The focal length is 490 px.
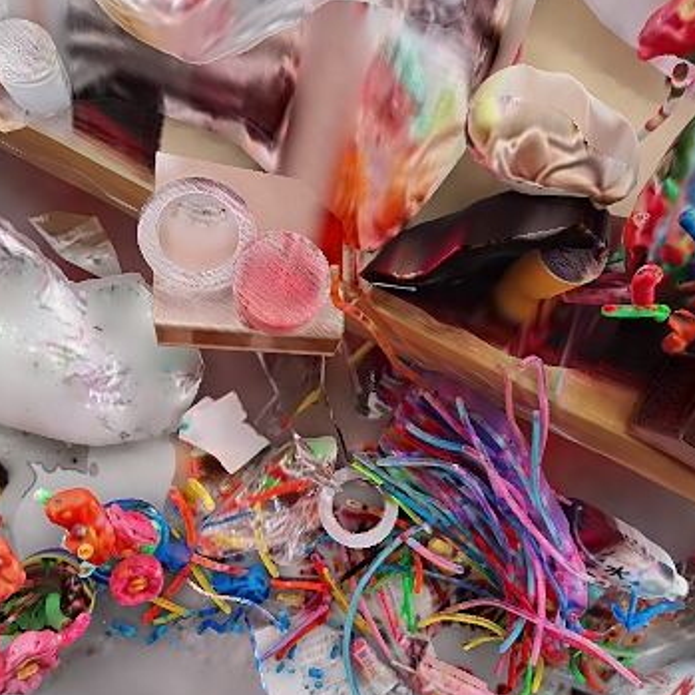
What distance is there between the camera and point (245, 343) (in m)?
0.364

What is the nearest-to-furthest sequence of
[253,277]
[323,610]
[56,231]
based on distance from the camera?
1. [253,277]
2. [56,231]
3. [323,610]

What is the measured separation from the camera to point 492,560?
45.6cm

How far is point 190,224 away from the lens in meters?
0.357

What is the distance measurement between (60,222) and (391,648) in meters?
0.507

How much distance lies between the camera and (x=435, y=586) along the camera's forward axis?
19.42 inches

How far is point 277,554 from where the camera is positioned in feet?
1.517

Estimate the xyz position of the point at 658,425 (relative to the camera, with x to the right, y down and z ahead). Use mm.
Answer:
(246, 62, 389)

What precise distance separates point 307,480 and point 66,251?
11.84 inches

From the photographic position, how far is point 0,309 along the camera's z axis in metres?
0.396

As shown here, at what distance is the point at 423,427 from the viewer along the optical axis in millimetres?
470

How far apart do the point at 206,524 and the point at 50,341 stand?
21.1 cm

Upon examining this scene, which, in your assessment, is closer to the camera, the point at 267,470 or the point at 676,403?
the point at 676,403

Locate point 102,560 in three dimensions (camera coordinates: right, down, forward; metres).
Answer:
(-0.170, 0.148, 0.332)

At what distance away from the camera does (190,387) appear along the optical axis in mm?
446

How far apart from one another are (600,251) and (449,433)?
0.663 feet

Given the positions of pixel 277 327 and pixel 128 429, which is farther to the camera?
pixel 128 429
